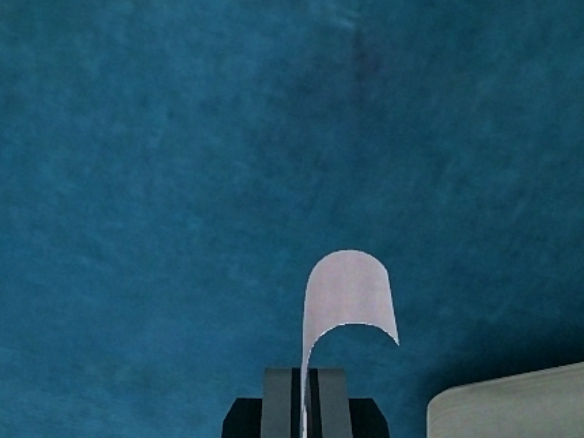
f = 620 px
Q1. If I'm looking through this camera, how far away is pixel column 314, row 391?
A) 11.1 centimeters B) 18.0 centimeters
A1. A)

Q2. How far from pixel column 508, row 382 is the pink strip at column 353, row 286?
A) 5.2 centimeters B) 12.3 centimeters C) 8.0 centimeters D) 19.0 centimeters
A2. D)

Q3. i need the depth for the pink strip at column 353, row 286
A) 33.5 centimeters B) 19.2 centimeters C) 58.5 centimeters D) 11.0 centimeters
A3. D)

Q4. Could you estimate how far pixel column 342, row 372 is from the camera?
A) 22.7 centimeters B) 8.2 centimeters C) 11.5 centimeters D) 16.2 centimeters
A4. C)

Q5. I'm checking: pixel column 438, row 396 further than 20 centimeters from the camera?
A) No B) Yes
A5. B)

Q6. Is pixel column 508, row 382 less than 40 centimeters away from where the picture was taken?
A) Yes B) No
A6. A)

